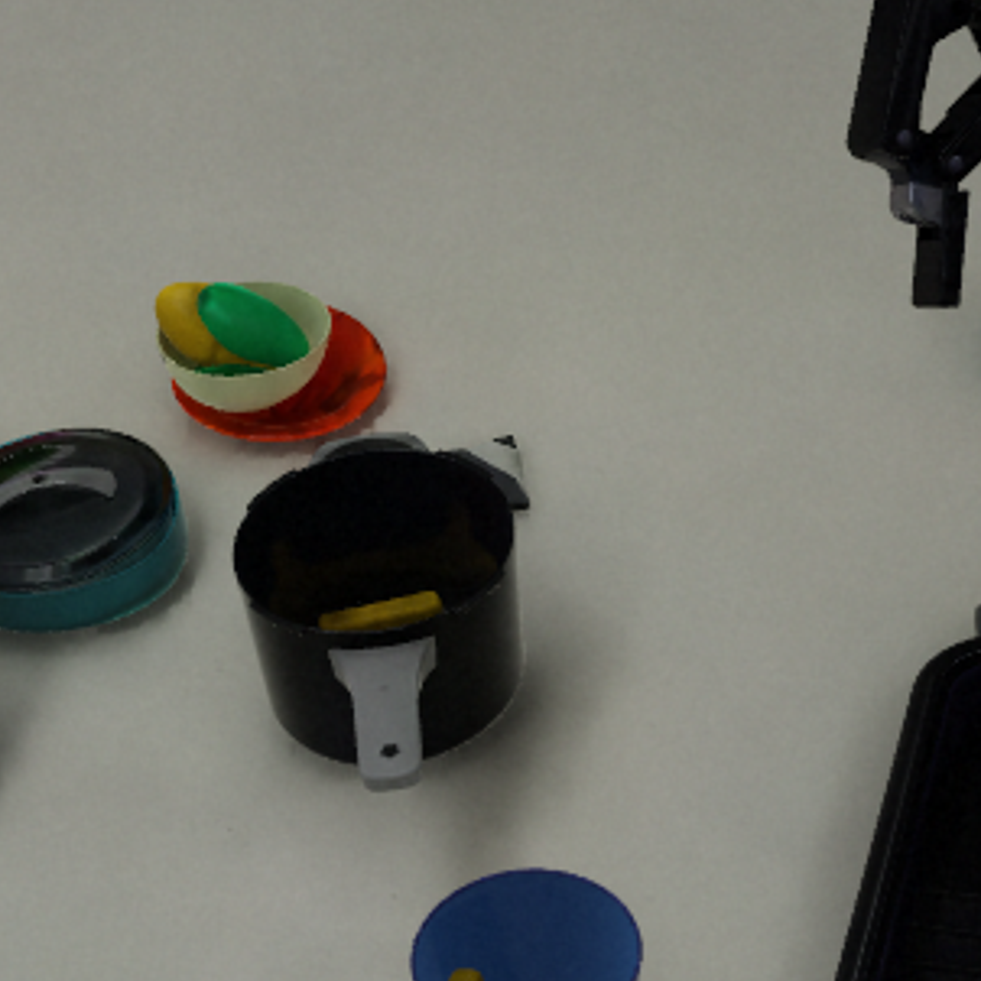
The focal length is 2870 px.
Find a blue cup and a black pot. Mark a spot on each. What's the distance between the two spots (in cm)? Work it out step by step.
Blue cup: at (511, 920), depth ≈ 100.4 cm
Black pot: at (352, 531), depth ≈ 120.5 cm
Gap across the image ≈ 14.8 cm
Depth gap = 120.5 - 100.4 = 20.1 cm
Straight-line distance = √(gap across the image² + depth gap²) = √(14.8² + 20.1²) = 25.0 cm
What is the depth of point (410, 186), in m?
1.479
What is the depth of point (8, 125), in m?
1.585
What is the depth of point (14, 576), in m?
1.231
